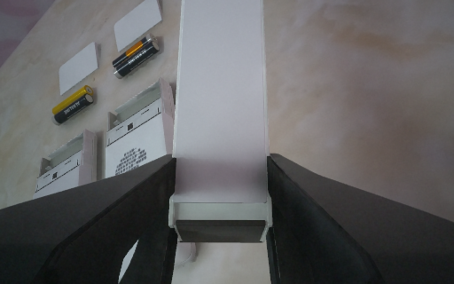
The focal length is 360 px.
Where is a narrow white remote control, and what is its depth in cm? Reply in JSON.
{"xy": [241, 221], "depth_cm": 9.5}
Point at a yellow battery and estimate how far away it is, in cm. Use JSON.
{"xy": [68, 101], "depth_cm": 31.9}
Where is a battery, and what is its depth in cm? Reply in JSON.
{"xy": [132, 61], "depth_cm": 29.1}
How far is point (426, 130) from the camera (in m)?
0.15
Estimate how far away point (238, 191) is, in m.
0.10
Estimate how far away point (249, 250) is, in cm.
17.4
